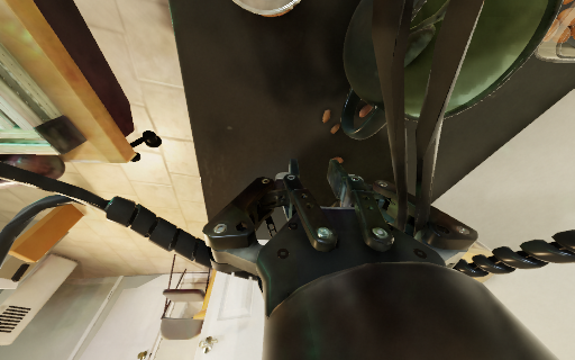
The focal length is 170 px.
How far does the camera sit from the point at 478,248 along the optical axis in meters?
0.196

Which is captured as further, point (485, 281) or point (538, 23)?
point (485, 281)

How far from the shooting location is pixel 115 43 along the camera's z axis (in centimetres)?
74.1

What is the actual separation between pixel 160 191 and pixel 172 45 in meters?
1.060

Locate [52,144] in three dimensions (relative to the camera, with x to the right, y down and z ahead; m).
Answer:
(-0.310, -0.047, 0.223)

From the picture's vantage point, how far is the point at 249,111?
9.08 inches

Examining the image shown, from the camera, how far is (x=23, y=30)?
0.178 meters

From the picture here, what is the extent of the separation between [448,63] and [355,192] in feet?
0.270

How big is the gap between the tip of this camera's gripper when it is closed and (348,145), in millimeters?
133

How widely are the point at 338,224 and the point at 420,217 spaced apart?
43 millimetres

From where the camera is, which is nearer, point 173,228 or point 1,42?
point 173,228

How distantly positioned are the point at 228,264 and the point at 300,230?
0.131ft

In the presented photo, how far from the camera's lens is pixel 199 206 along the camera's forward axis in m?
1.507

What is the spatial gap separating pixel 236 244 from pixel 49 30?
0.343 metres

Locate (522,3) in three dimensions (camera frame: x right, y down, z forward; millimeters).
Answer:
(145, -108, 104)

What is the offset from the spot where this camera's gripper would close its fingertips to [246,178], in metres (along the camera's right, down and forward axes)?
(-0.100, 0.009, 0.141)

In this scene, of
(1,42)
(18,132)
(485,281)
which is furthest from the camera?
(485,281)

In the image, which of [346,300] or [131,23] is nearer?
[346,300]

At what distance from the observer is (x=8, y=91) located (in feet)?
0.616

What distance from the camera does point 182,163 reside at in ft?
3.896

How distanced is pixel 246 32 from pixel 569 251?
0.261 metres

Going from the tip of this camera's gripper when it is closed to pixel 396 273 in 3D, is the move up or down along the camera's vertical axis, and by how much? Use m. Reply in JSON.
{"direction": "down", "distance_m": 0.034}

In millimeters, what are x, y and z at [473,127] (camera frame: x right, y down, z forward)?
(284, -80, 258)

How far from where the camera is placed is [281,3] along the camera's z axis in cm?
12.1

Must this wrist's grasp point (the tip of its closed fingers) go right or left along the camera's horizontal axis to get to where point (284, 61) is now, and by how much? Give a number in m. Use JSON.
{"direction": "left", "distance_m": 0.028}

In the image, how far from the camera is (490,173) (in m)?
0.294

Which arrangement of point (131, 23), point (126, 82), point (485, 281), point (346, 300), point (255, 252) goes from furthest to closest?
point (126, 82)
point (131, 23)
point (485, 281)
point (255, 252)
point (346, 300)
